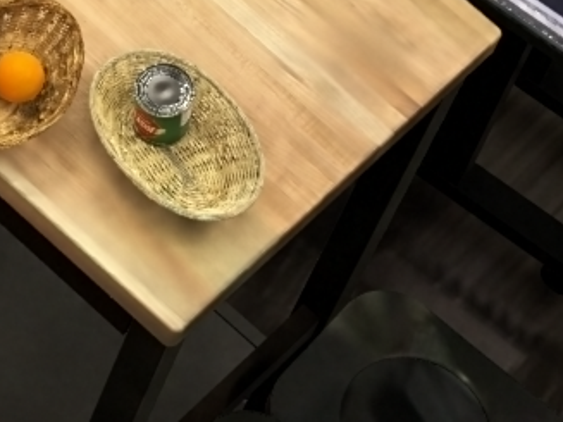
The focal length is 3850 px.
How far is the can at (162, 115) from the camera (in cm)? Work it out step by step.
True size: about 9.8 cm
Edge pixels: (160, 147), (166, 64)
Size in the image = sqrt((166 - 160)^2 + (147 - 64)^2) = 83 px
Depth = focal length * true size / size in the image = 3850 * 9.8 / 83 = 454.6 cm
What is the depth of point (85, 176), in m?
4.297
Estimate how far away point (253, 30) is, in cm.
445.5
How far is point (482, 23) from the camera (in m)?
4.526
